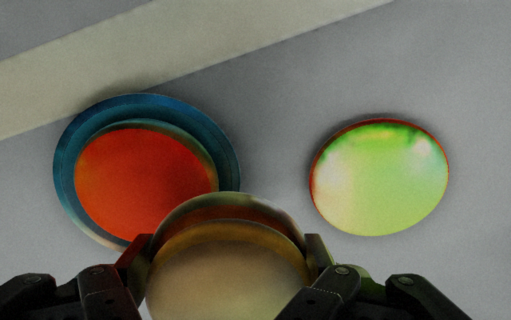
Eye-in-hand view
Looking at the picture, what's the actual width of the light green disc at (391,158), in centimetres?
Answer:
Approximately 7.4 centimetres.
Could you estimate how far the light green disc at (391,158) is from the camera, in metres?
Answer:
Approximately 0.200 metres.
